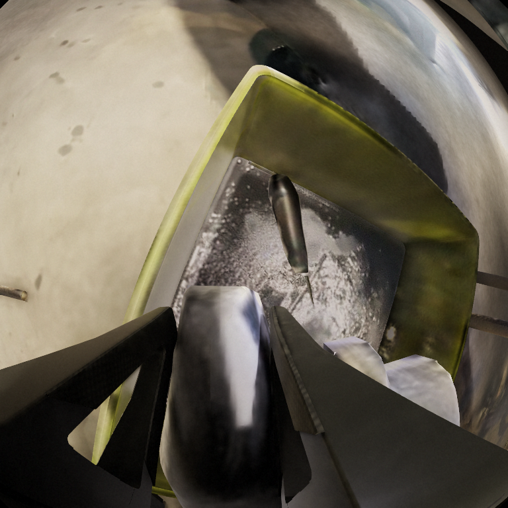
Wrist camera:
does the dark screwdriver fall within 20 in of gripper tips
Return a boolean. True
